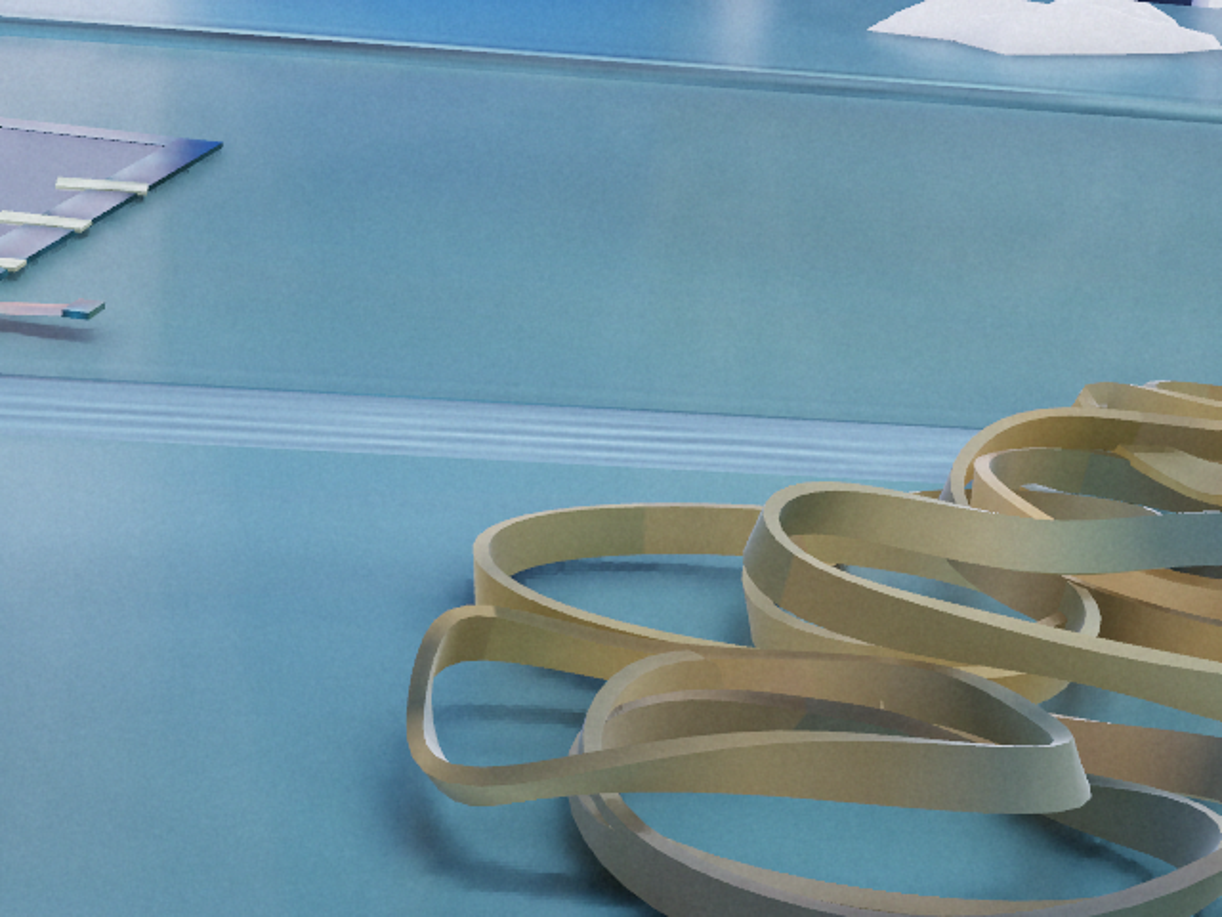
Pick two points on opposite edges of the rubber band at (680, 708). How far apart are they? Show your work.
True span: about 7.1 cm
Opposite edges: (407, 704), (1049, 714)
Span in the image = sqrt((1049 - 407)^2 + (714 - 704)^2) = 642 px
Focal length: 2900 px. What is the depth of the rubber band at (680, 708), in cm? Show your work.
Distance from the camera = focal length * true span / span in the image = 2900 * 7.1 / 642 = 32.1 cm
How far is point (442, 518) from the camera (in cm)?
41.9
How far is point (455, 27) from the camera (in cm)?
96.1
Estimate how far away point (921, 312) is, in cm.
61.5
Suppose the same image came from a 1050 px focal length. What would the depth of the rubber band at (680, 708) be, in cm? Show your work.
Distance from the camera = focal length * true span / span in the image = 1050 * 7.1 / 642 = 11.6 cm
